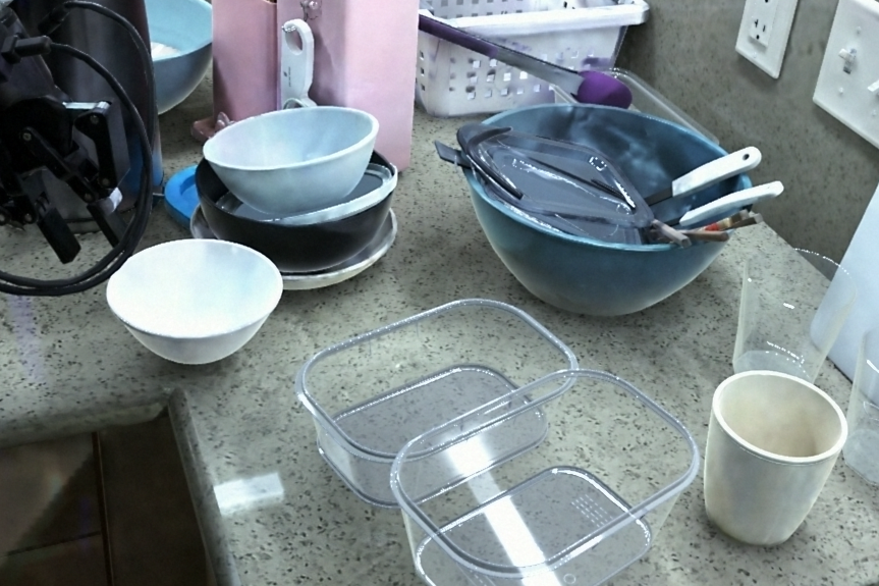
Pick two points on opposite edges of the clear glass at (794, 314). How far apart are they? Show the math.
Actual span ≈ 8.2 cm
Opposite edges: (739, 307), (844, 321)
Span in the image = sqrt((844 - 739)^2 + (321 - 307)^2) = 106 px
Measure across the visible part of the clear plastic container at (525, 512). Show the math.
Actual span ≈ 19.9 cm
Opposite edges: (412, 557), (685, 428)
Span in the image = sqrt((685 - 412)^2 + (557 - 428)^2) = 302 px
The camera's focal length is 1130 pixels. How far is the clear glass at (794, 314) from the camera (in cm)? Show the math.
Distance from the camera = focal length * actual span / span in the image = 1130 * 8.2 / 106 = 87.4 cm
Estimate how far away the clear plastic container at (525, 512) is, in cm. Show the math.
Distance from the camera = focal length * actual span / span in the image = 1130 * 19.9 / 302 = 74.5 cm
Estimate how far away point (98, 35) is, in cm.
91.7
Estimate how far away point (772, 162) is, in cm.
114.6
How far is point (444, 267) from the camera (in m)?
1.023
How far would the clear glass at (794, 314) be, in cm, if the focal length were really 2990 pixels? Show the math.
Distance from the camera = focal length * actual span / span in the image = 2990 * 8.2 / 106 = 231.3 cm
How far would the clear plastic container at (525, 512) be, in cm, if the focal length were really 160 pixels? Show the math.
Distance from the camera = focal length * actual span / span in the image = 160 * 19.9 / 302 = 10.5 cm
